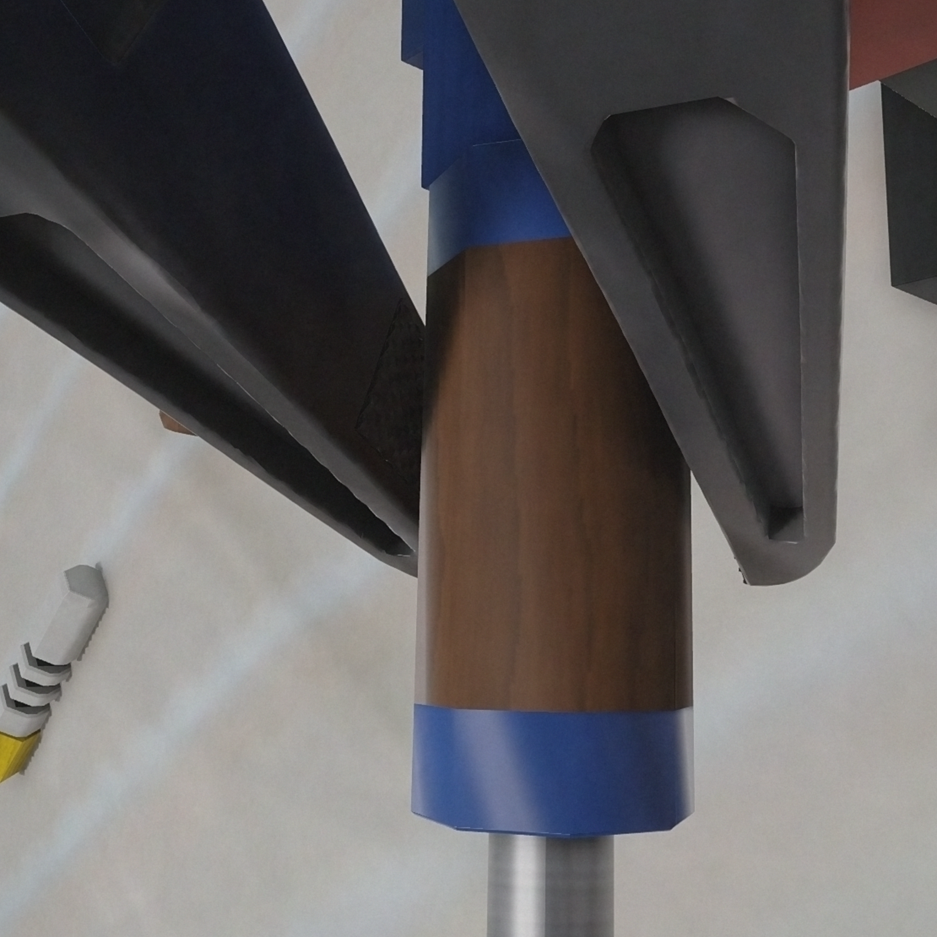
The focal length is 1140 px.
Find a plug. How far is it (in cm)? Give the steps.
Position in the image: (42, 664)
Opposite edges: (17, 660), (59, 682)
Apparent size = sqrt((59 - 17)^2 + (682 - 660)^2) = 47 px
Physical size: about 1.6 cm
Depth = focal length * physical size / apparent size = 1140 * 1.6 / 47 = 38.8 cm
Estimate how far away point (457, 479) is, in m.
0.080
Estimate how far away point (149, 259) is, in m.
0.064
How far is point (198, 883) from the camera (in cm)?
32.3
